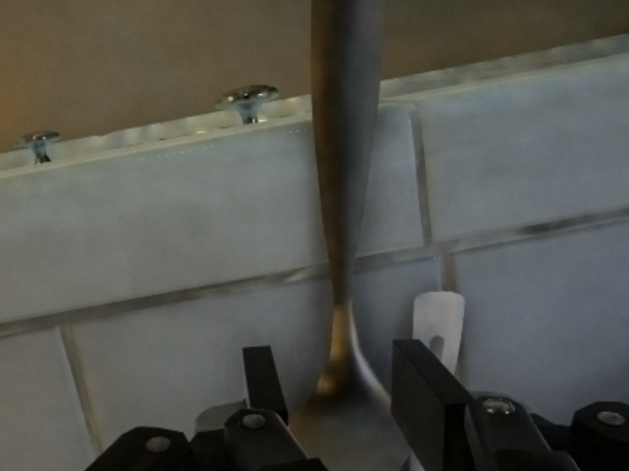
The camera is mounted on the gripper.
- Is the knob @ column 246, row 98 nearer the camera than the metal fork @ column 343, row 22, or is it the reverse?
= metal fork
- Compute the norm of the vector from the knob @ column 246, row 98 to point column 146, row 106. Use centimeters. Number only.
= 80.2
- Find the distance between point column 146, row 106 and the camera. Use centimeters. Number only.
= 104.7
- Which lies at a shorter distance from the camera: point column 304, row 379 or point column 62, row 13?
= point column 304, row 379
